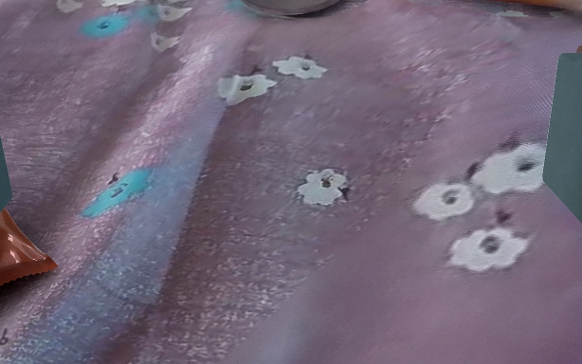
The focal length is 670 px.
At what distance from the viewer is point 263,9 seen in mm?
374

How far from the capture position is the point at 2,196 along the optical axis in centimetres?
9.6

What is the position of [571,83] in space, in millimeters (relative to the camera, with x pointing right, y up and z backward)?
(37, 13, -89)

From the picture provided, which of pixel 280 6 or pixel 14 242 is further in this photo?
pixel 280 6

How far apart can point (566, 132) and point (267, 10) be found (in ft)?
0.986

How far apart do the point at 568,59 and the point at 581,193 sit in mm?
18

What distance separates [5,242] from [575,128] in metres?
0.202

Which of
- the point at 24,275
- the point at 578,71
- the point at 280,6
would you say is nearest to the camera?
the point at 578,71

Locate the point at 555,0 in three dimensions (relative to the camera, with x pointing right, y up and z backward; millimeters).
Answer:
(140, 96, -355)

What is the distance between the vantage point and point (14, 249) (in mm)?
235

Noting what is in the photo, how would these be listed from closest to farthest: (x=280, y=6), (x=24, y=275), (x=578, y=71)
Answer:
(x=578, y=71)
(x=24, y=275)
(x=280, y=6)

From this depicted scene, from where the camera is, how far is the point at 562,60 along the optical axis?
3.62 inches

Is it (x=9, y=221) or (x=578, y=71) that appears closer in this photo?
(x=578, y=71)

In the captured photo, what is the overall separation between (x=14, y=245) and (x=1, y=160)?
0.501ft

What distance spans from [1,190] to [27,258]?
0.153 m

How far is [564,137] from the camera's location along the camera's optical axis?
92 mm

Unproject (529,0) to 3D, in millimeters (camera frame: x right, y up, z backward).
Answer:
(128, 97, -360)

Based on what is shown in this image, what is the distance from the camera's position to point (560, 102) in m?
0.093

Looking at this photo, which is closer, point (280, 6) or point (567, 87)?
point (567, 87)

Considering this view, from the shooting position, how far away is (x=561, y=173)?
93mm

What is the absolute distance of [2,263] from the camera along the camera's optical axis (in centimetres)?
23.1

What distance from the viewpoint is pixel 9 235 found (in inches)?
9.29
